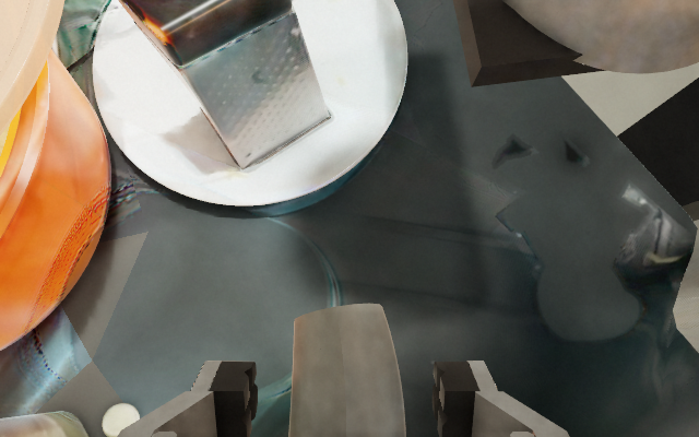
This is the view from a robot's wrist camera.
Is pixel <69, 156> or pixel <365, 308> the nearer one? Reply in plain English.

pixel <365, 308>

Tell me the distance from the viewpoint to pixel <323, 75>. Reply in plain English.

It's roughly 43.6 cm from the lens.

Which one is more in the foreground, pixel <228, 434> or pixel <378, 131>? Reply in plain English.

That would be pixel <228, 434>.

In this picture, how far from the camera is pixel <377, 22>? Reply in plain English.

About 43.3 cm.

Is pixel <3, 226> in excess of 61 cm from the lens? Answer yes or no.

no

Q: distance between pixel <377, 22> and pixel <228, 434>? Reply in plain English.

Around 37.8 cm.

